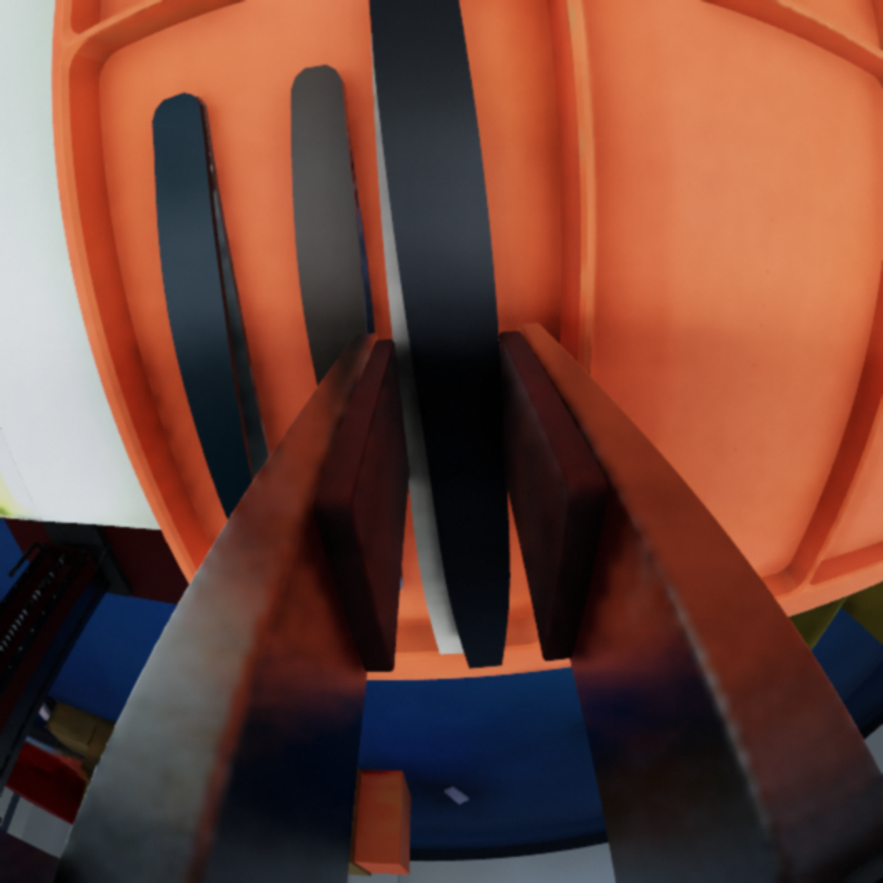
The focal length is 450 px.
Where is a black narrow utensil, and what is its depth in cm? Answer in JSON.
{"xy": [458, 413], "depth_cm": 7.0}
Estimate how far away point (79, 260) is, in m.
0.067
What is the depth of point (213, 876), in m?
0.010
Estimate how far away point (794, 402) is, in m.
0.098
